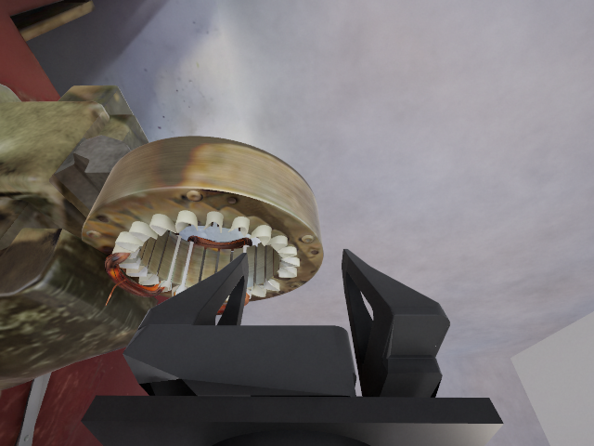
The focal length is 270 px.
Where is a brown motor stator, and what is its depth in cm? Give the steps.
Position in the image: (121, 220)
Endpoints: (85, 220), (319, 220)
Apparent size = 319 - 85 = 234 px
Physical size ≈ 12.0 cm
Depth = focal length * physical size / apparent size = 270 * 12.0 / 234 = 13.8 cm
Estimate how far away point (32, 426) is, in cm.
26.9
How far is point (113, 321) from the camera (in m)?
0.17
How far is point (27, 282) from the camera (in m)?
0.12
